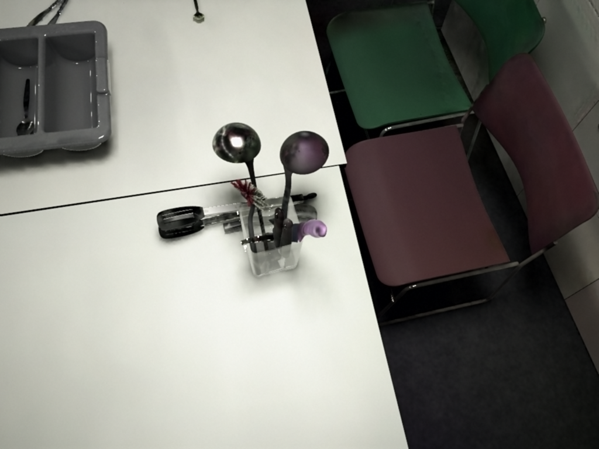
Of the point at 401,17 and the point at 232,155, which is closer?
the point at 232,155

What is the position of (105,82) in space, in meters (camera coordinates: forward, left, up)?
(1.182, 0.419, 0.306)

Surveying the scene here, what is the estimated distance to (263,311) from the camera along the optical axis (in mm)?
1122

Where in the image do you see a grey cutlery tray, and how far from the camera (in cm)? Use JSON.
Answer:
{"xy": [58, 100], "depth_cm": 124.5}

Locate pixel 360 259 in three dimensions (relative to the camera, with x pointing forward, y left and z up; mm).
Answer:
(1175, -130, -75)

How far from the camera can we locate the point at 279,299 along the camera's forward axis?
1133mm

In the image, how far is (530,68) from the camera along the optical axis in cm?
136.2

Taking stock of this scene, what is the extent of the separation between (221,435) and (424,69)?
4.178 feet

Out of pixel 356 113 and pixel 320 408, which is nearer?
pixel 320 408

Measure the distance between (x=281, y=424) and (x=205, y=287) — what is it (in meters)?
0.31

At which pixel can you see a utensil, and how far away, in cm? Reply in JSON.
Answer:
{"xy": [21, 129], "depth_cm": 123.8}

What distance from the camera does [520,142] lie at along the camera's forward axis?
147.1 cm

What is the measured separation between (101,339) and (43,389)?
13.5cm

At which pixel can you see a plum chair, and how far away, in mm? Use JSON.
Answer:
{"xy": [430, 185], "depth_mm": 1581}

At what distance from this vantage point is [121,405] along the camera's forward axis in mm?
1040

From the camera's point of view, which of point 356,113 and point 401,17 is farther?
point 401,17

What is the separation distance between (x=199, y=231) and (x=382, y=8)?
1.08 metres

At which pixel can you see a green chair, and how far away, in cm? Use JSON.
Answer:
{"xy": [381, 51], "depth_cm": 175.3}

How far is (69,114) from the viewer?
4.127 ft

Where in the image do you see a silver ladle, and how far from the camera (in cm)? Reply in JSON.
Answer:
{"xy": [236, 142], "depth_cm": 96.1}

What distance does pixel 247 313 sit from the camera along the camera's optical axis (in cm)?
111.9

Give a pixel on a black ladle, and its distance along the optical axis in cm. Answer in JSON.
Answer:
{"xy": [299, 150], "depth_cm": 96.9}

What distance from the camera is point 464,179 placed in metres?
1.61
